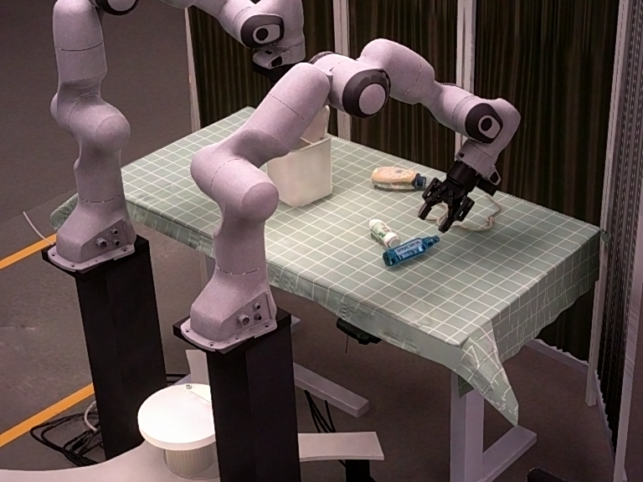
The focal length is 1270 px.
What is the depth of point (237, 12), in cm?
307.6
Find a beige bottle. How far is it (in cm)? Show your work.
Position in the image: (385, 182)
Edges: (371, 175), (414, 179)
Size in the image = √((414 − 371)² + (179 − 175)²) = 43 px
Real size ≈ 11.5 cm
Depth = focal length × real size / size in the image = 1270 × 11.5 / 43 = 339.7 cm
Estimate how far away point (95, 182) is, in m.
3.018
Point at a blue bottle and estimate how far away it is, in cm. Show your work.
Position in the image: (406, 253)
Edges: (383, 261), (432, 240)
Size in the image = √((432 − 383)² + (261 − 240)²) = 53 px
Real size ≈ 13.5 cm
Depth = focal length × real size / size in the image = 1270 × 13.5 / 53 = 323.5 cm
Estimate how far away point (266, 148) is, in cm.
265.5
